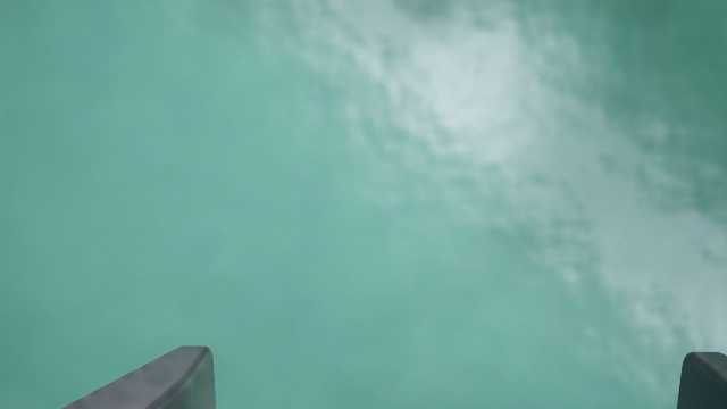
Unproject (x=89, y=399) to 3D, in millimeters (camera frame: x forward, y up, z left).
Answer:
(86, -20, 29)

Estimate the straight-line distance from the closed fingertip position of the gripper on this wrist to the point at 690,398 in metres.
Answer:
0.031

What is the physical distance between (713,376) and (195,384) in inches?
2.40

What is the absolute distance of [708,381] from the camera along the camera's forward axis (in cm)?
9.8

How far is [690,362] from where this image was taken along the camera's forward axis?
0.340 ft

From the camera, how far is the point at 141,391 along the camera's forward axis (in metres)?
0.088

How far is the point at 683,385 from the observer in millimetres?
106

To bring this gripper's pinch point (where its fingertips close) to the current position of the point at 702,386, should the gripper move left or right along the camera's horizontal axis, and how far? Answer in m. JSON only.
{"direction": "right", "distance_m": 0.030}

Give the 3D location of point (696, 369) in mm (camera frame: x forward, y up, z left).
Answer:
(101, -20, -41)

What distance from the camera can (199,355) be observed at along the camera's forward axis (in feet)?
0.334

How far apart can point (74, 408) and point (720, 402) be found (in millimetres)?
71

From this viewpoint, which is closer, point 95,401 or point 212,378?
point 95,401

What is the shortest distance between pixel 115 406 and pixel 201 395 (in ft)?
0.059

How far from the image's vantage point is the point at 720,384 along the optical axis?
0.094 metres

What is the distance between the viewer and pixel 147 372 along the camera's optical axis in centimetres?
9.5

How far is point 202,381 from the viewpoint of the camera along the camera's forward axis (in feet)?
0.333

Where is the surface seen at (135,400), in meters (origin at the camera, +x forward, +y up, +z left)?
(0.086, -0.020, 0.024)

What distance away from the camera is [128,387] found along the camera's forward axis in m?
0.089

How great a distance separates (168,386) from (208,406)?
16mm

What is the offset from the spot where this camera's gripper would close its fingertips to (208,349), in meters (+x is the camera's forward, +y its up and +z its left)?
(-0.004, 0.006, 0.031)
